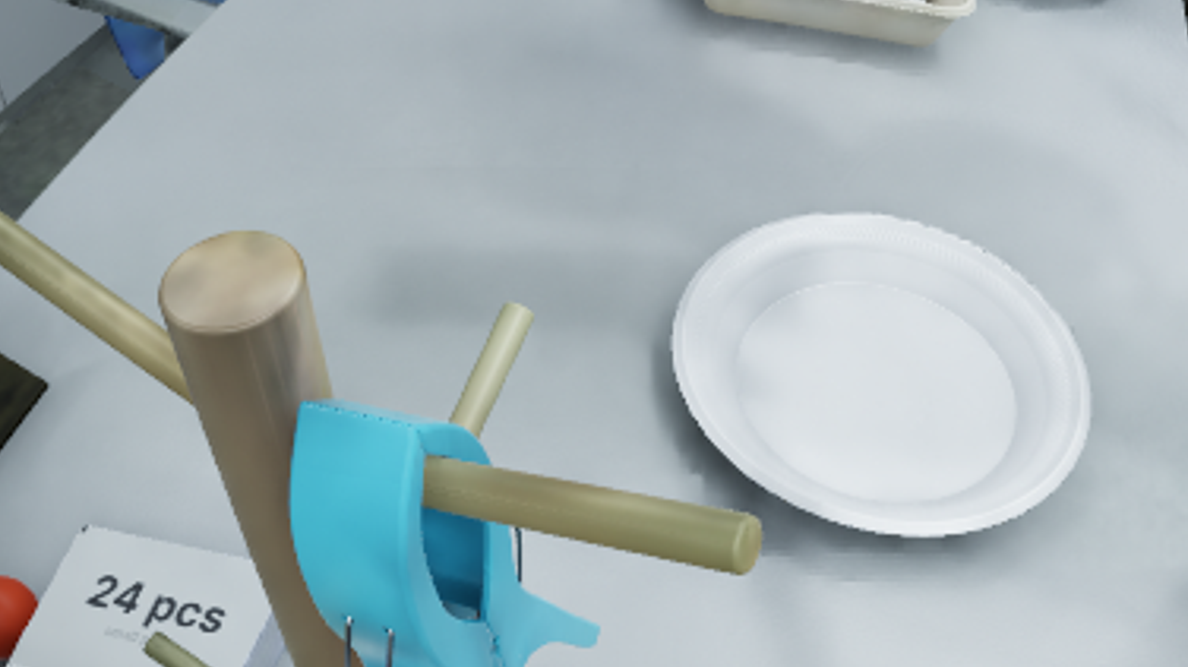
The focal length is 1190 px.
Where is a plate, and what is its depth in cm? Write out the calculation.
Position in the image: (949, 412)
Endpoints: (679, 306), (1083, 440)
Size in the image = sqrt((1083 - 679)^2 + (440 - 306)^2) = 426 px
Actual size ≈ 22.2 cm
Distance = focal length * actual size / size in the image = 1190 * 22.2 / 426 = 62.0 cm
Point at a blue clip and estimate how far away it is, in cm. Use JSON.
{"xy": [450, 573], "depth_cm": 24.0}
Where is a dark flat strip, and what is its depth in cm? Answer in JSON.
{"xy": [7, 390], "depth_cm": 63.6}
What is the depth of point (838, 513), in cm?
53.8
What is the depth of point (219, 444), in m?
0.20
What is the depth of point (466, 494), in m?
0.18
